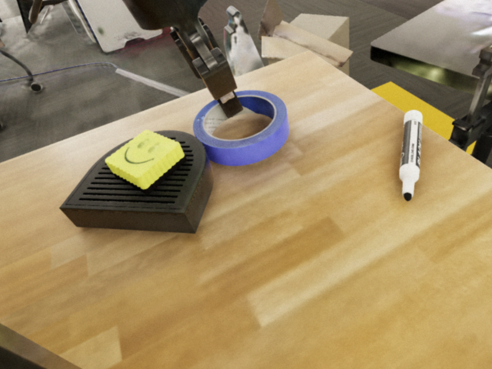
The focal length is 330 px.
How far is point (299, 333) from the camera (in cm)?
22.3
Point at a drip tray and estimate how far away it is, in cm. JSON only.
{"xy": [113, 215], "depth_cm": 28.9}
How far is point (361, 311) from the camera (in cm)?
22.8
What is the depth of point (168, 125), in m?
0.42
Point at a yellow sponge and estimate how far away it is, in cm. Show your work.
Pixel: (146, 173)
Endpoints: (121, 180), (174, 141)
Size in pixels = √((174 − 121)² + (180 − 141)²) = 66 px
Real size ≈ 5.8 cm
Distance from the camera = focal length × real size / size in pixels = 330 × 5.8 / 66 = 29.0 cm
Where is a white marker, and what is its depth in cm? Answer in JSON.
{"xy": [412, 154], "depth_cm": 30.5}
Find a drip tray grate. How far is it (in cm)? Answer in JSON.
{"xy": [177, 181], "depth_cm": 29.9}
